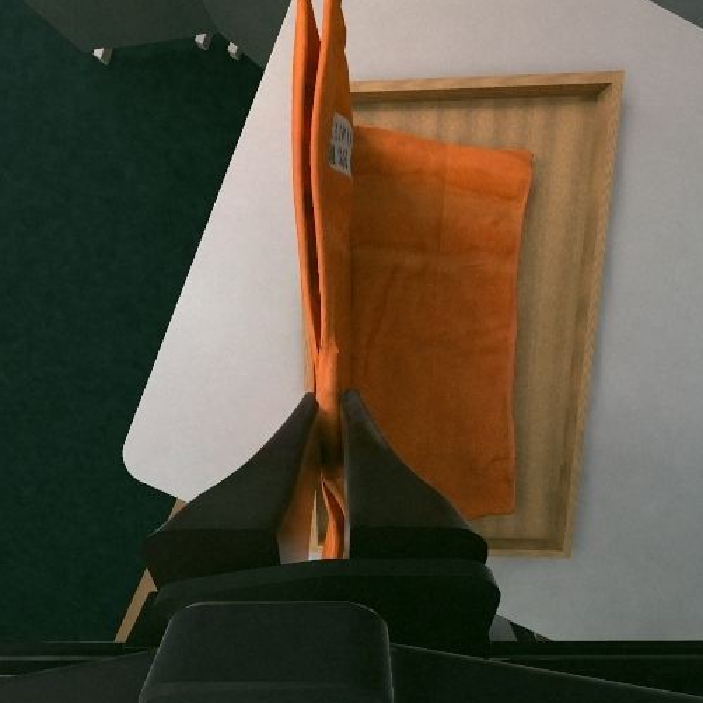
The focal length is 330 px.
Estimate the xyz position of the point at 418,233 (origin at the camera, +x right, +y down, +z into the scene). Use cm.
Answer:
(5.7, -10.1, 28.8)

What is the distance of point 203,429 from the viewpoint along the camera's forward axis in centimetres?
35.1

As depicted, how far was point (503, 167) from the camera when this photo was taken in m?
0.28

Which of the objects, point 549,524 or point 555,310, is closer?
point 555,310

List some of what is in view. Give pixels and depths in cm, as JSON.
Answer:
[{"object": "wooden tray wall", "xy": [586, 83], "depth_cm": 26.7}]

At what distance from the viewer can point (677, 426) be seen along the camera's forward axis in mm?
334

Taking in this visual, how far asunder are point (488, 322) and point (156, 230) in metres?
1.10

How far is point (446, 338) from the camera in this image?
308mm

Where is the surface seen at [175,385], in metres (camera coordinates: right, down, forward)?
(-0.182, 0.036, 0.345)

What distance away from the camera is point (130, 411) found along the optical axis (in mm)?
1147

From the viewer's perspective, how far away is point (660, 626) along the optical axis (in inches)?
14.58

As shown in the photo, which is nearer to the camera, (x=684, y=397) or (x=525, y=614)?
(x=684, y=397)

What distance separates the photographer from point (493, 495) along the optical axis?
0.32 meters

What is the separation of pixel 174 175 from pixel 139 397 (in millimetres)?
726

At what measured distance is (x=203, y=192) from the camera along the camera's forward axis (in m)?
1.02

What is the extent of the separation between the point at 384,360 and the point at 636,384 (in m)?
0.25

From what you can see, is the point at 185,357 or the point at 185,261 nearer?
the point at 185,357

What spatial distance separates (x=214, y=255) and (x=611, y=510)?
1.570 ft
